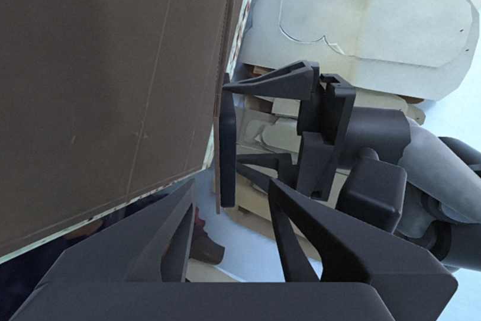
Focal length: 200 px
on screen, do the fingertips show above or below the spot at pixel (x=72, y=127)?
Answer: Below.
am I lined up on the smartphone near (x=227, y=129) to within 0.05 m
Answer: Yes.
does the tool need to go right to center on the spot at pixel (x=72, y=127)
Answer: No.
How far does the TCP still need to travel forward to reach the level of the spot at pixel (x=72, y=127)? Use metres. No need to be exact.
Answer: 0.17 m.
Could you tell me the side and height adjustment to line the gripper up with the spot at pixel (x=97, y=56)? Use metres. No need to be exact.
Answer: 0.19 m to the left and 0.07 m up.
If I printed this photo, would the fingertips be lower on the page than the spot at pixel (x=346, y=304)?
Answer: No.
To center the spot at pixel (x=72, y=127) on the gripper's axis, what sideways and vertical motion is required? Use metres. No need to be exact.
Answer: 0.22 m to the left and 0.03 m down.
